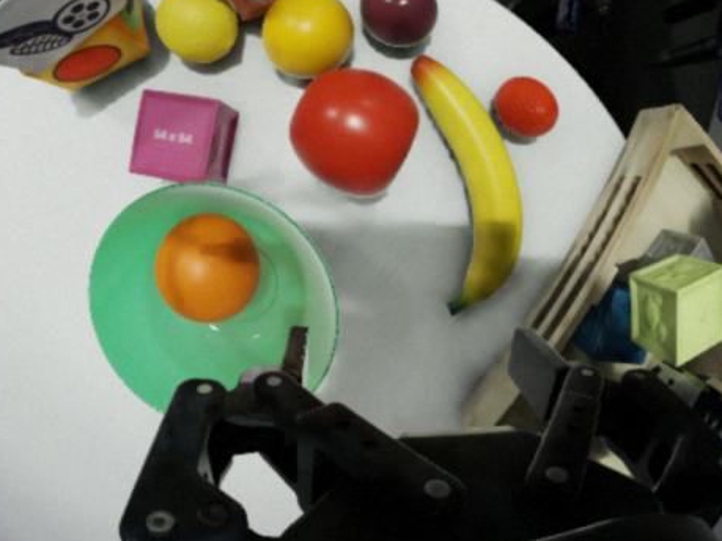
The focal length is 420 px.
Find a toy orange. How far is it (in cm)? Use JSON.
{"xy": [224, 274], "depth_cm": 23.9}
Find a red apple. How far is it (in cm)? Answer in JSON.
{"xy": [343, 134], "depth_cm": 21.9}
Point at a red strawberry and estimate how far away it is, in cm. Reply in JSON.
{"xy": [529, 95], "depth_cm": 24.4}
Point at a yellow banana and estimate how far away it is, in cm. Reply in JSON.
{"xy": [497, 191], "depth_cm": 26.1}
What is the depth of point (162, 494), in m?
0.07
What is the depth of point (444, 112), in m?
0.26
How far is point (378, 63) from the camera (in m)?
0.28
